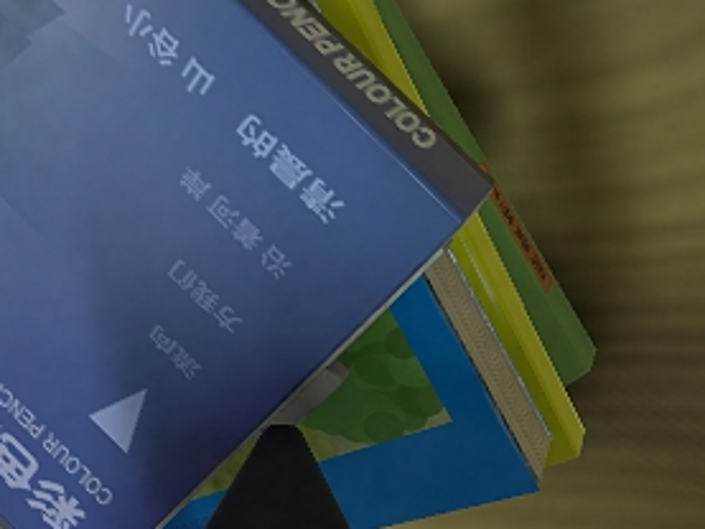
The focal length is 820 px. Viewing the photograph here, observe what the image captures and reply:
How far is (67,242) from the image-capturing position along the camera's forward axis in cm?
11.2

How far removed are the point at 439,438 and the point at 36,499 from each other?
0.223 feet

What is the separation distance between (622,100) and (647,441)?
0.066 metres

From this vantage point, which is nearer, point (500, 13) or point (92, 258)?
point (92, 258)

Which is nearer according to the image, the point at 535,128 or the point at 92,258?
the point at 92,258

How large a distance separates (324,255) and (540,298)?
60mm

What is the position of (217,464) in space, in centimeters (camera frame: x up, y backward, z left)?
(-2.9, -11.7, 1.9)

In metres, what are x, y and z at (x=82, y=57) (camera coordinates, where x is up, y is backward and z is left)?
(0.026, -0.100, 0.033)

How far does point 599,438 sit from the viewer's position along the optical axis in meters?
0.161

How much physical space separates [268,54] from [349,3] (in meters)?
0.032

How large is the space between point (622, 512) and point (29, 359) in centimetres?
11.7

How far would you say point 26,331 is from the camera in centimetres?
12.2

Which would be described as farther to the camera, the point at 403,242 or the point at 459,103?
the point at 459,103

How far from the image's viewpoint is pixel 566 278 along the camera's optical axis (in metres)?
0.151

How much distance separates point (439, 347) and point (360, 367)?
0.044ft

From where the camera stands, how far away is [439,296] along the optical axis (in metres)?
0.115

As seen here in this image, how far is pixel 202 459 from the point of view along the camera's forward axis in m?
0.118

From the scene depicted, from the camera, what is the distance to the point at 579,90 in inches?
5.44

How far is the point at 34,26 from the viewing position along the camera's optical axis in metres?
0.101

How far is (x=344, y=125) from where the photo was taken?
9.0cm

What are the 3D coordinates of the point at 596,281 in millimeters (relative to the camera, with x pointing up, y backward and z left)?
(-3, -149, -44)
